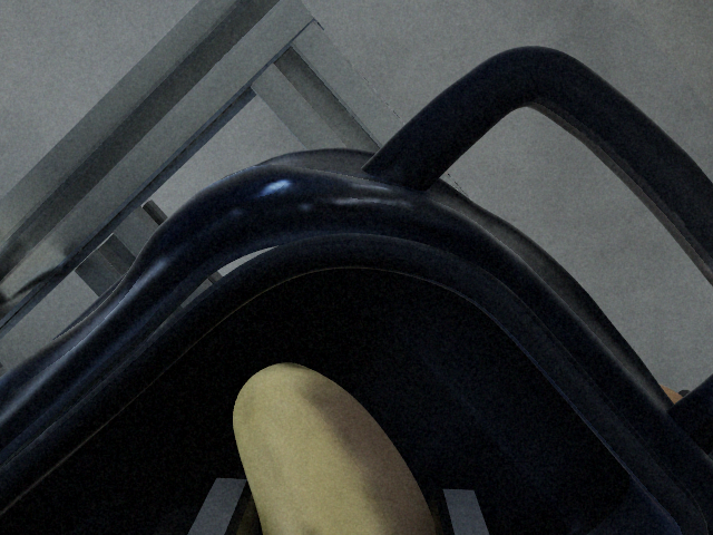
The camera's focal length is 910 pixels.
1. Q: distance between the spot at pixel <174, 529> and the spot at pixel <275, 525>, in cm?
approx 1.7 cm
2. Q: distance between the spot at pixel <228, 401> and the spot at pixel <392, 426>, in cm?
approx 3.2 cm
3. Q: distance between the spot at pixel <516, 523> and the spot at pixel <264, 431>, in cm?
approx 6.9 cm
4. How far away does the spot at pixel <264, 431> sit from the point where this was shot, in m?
I'd say 0.132 m.
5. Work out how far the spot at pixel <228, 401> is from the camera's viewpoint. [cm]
Close to 17.4 cm.
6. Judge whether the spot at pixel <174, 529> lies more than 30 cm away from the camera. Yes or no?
No.
